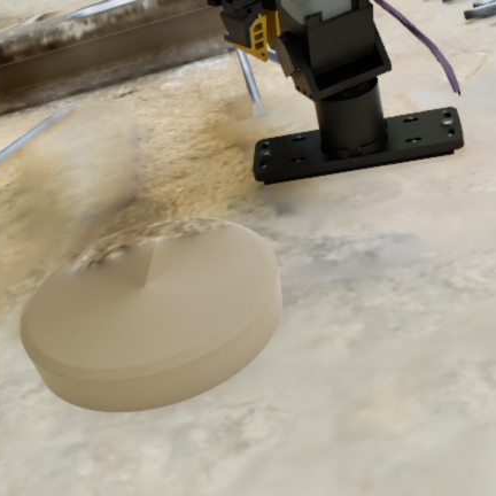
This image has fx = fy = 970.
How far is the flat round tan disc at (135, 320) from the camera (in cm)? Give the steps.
True size ~ 20.4 cm
Edge pixels: (28, 357), (278, 273)
Apparent size = sqrt((278 - 28)**2 + (357 - 273)**2) = 264 px
Distance from the camera = focal length * true size / apparent size = 970 * 20.4 / 264 = 75.0 cm
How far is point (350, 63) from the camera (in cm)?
91.3
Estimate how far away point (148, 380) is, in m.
0.695
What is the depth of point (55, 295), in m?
0.804
